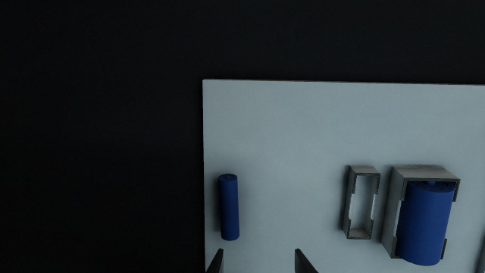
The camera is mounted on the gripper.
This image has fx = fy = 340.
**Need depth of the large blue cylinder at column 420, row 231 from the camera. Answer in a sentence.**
I'd say 237 millimeters.

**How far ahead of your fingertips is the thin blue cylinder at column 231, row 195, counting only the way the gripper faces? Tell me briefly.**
Still 47 millimeters.

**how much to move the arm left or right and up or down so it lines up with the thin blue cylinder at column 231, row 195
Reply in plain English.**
18 millimeters left and 25 millimeters up to line up with the thin blue cylinder at column 231, row 195.

